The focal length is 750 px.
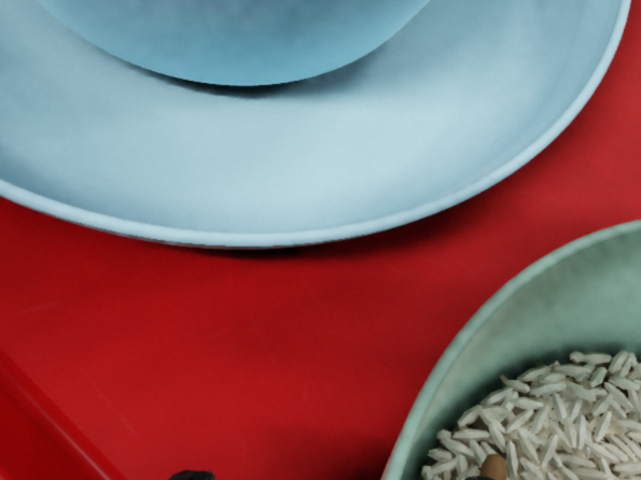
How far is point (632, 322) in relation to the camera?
138 millimetres

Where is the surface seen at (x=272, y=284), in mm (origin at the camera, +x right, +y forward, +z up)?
(-10, 146, -9)

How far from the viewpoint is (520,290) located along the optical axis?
0.336ft

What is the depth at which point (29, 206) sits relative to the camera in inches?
4.67

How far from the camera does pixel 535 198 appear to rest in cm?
16.6

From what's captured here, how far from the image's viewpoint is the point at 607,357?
5.49 inches

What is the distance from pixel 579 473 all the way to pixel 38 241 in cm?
10.6

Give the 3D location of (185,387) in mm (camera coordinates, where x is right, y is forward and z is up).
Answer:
(-24, 136, -27)

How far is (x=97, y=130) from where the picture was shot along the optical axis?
14.7 cm

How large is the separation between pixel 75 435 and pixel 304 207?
0.196ft

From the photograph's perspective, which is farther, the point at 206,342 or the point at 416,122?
the point at 416,122

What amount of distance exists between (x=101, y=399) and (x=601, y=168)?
0.120 metres

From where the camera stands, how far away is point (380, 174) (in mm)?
156

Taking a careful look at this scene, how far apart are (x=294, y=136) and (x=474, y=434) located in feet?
0.227

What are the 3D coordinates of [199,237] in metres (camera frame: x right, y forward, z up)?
(-0.020, 0.122, 0.000)

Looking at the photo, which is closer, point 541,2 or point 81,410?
point 81,410

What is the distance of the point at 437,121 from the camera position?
16.5cm

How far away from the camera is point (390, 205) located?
0.151 m

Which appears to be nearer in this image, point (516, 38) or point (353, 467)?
point (353, 467)

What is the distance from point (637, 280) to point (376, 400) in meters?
0.051

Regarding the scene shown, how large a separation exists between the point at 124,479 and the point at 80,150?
0.062 m
